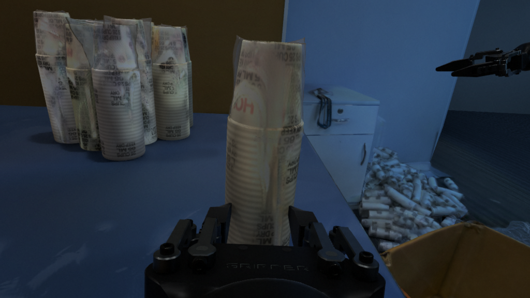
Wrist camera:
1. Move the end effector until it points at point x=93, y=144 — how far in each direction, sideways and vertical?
9.1 inches left and 1.1 inches up, then it's aligned.
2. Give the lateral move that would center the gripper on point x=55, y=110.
11.3 inches left to line up with point x=55, y=110.
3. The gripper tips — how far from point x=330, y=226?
It measures 4.1 inches.
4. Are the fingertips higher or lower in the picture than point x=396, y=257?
The fingertips are higher in the picture.
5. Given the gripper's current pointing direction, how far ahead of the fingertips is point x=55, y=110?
Close to 8.6 inches.
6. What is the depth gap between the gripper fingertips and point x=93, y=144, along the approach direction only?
It's 8.2 inches.
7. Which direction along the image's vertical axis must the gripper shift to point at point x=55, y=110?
Shift up.
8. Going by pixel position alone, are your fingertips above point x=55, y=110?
No.
